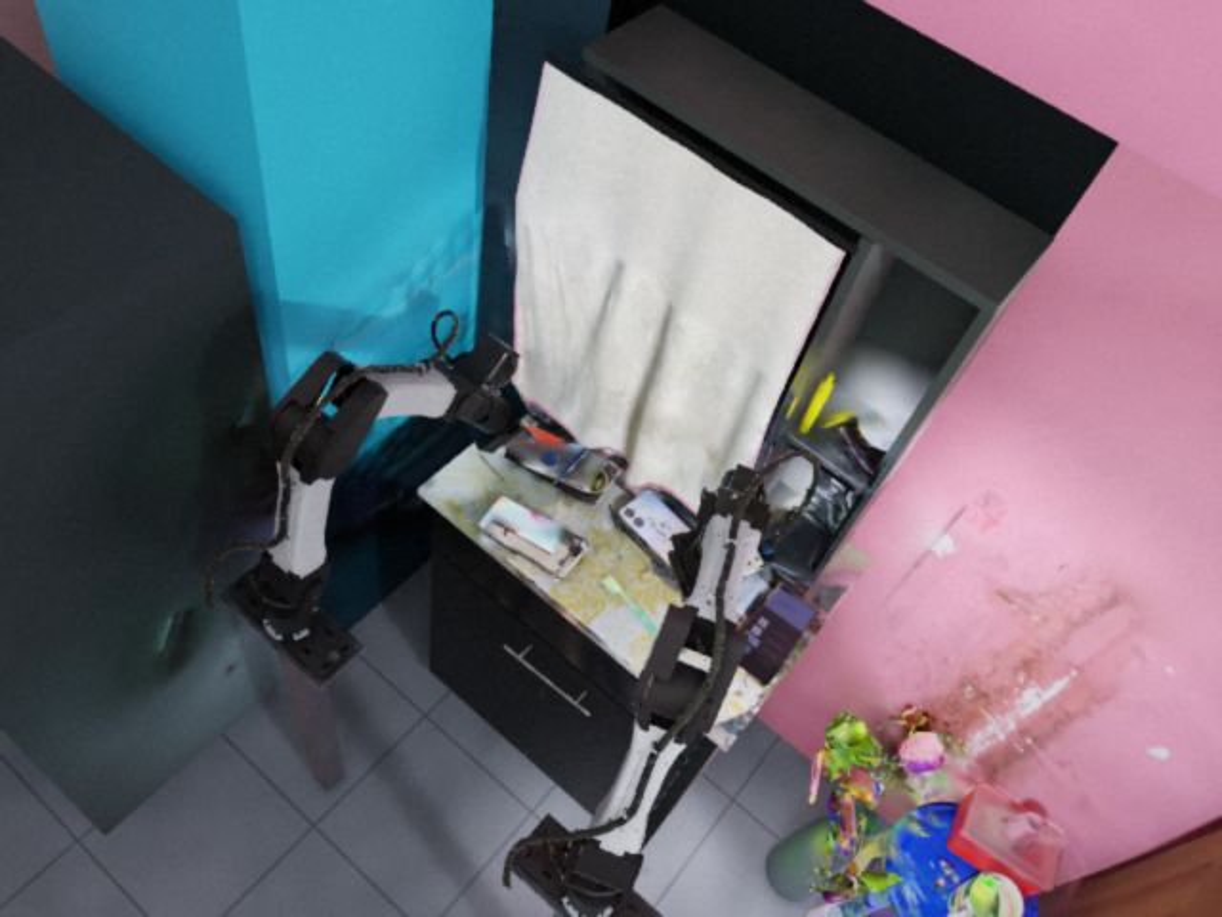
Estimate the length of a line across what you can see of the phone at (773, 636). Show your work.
Real size ≈ 8.6 cm
Edges: (748, 617), (794, 652)
Size in the image = √((794 − 748)² + (652 − 617)²) = 58 px
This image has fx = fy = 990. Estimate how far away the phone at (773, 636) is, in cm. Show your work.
Distance from the camera = focal length × real size / size in the image = 990 × 8.6 / 58 = 146.8 cm
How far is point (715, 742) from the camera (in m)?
1.43
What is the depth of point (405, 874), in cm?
192.2
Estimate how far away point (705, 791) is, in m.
2.11
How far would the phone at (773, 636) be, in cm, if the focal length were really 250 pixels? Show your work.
Distance from the camera = focal length × real size / size in the image = 250 × 8.6 / 58 = 37.1 cm
